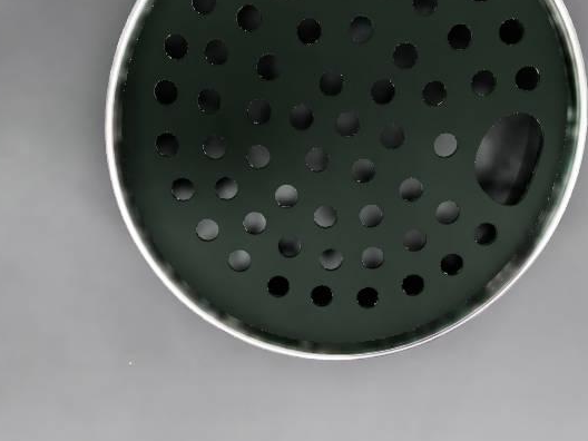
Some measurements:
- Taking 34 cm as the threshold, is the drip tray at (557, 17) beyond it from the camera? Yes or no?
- No
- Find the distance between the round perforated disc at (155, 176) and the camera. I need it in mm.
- Approximately 149 mm
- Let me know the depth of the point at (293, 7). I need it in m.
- Approximately 0.142 m
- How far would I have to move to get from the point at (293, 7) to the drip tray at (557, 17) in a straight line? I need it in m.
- Approximately 0.047 m
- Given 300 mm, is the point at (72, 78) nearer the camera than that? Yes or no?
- Yes
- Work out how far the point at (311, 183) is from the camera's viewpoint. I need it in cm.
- Approximately 15.1 cm
